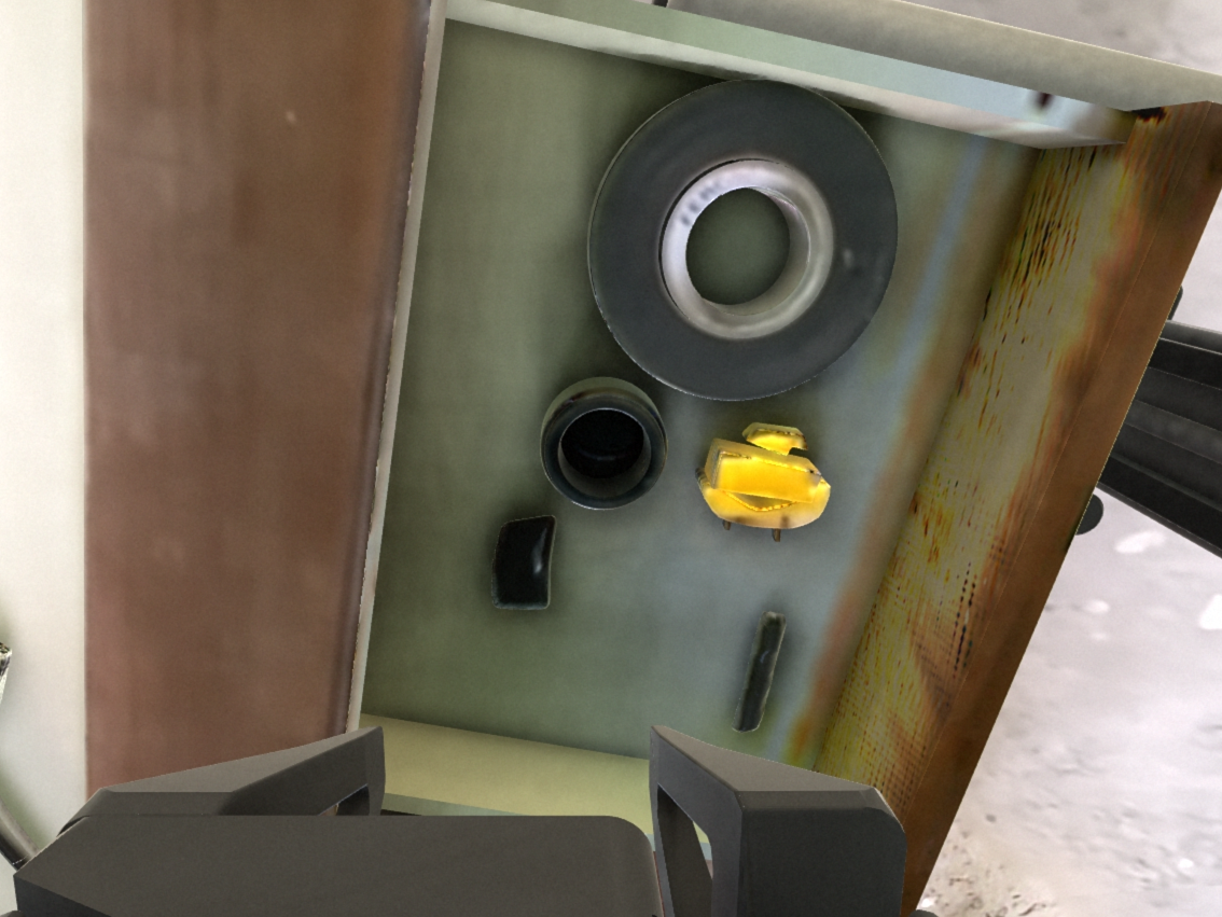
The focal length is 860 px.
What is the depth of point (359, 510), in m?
0.20
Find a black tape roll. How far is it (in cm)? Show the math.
Pixel: (787, 342)
Opposite edges: (600, 311), (886, 167)
Size in pixels = √((886 − 600)² + (311 − 167)²) = 320 px
Real size ≈ 7.7 cm
Depth = focal length × real size / size in pixels = 860 × 7.7 / 320 = 20.7 cm
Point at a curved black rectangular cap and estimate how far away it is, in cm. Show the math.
Pixel: (518, 565)
Opposite edges: (493, 558), (550, 564)
Size in pixels = √((550 − 493)² + (564 − 558)²) = 57 px
Real size ≈ 1.7 cm
Depth = focal length × real size / size in pixels = 860 × 1.7 / 57 = 25.6 cm
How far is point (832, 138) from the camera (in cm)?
20.6
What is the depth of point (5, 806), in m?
0.23
